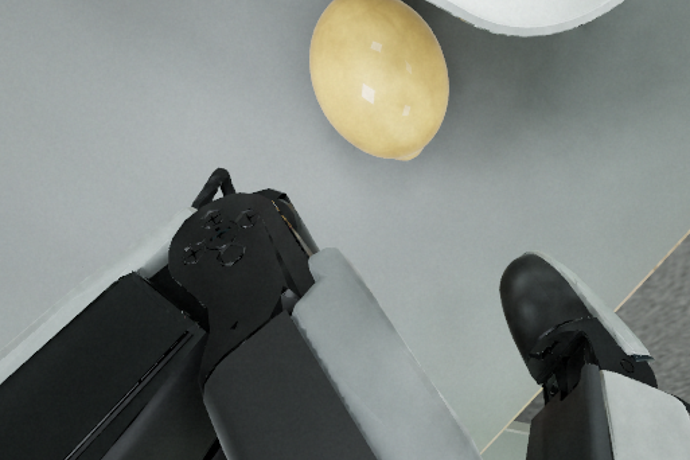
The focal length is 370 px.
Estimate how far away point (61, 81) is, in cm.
21.9
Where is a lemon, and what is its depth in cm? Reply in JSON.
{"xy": [370, 58], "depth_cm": 15.3}
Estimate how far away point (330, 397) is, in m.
0.032
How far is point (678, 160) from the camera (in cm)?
24.3
